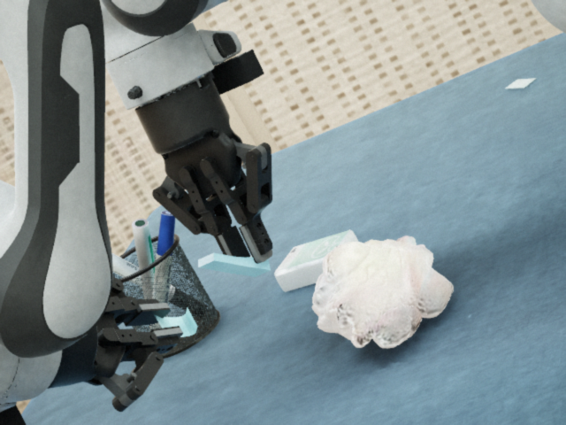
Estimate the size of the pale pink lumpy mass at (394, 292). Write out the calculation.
True size ~ 12.4 cm
Opposite edges: (312, 301), (452, 286)
Apparent size = sqrt((452 - 312)**2 + (301 - 286)**2) = 141 px
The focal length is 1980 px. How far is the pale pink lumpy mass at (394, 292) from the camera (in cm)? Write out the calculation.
Distance = focal length * true size / apparent size = 1980 * 12.4 / 141 = 174.1 cm
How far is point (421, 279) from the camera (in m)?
1.701
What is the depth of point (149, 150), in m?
2.699
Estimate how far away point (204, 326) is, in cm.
197.2
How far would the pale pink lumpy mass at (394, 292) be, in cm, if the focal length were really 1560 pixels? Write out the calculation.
Distance = focal length * true size / apparent size = 1560 * 12.4 / 141 = 137.2 cm
